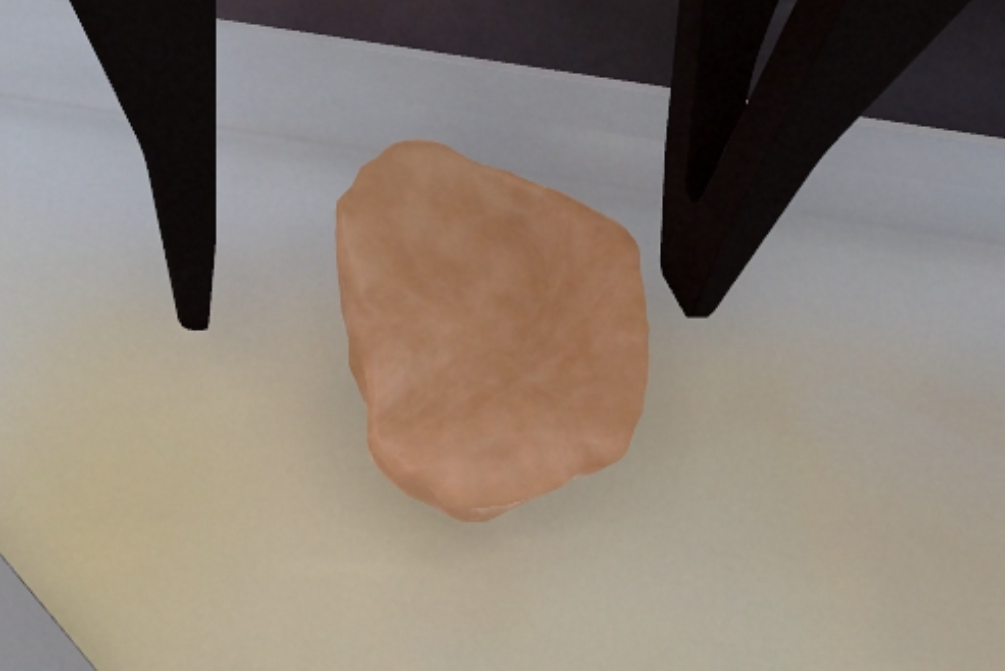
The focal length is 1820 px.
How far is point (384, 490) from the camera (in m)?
0.234
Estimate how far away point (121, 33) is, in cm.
18.8
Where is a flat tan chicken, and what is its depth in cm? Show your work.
Pixel: (496, 349)
Edge pixels: (348, 343), (645, 304)
Span in the image = √((645 − 348)² + (343 − 304)²) = 300 px
Real span ≈ 3.9 cm
Distance = focal length × real span / span in the image = 1820 × 3.9 / 300 = 23.7 cm
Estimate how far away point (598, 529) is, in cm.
23.6
